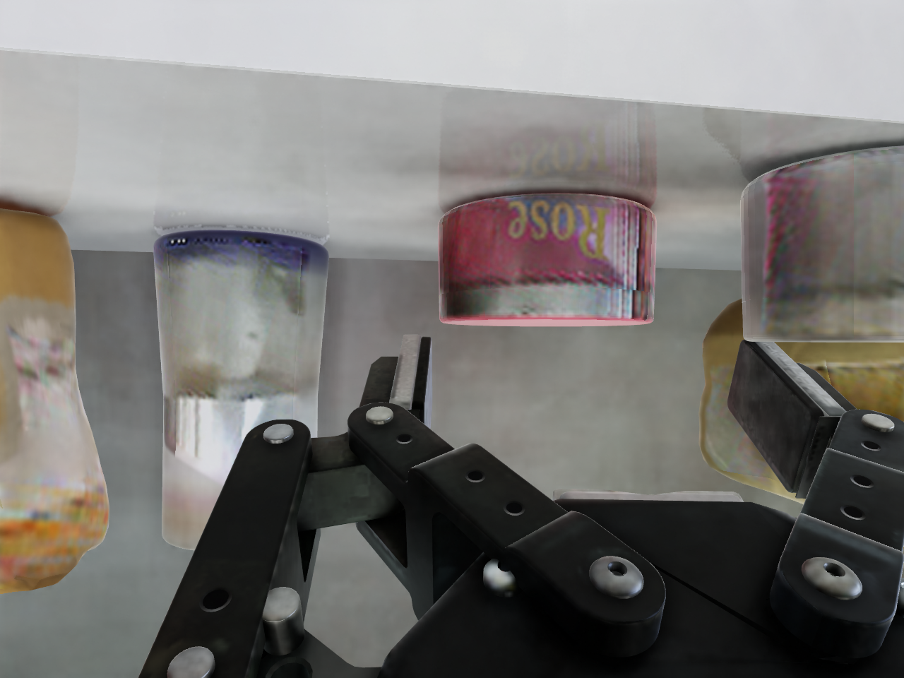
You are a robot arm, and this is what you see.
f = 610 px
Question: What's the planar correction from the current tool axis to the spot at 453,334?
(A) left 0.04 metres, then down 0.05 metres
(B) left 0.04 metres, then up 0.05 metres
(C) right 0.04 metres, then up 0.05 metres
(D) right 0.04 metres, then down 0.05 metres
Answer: A

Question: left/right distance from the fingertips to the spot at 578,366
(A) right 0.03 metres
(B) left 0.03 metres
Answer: A

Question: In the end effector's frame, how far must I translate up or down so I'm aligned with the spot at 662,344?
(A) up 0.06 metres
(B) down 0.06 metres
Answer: B

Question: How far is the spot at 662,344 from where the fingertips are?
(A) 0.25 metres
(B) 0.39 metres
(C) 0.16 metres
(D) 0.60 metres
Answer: C

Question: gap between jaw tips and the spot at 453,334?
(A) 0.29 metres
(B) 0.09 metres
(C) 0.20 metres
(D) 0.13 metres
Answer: D

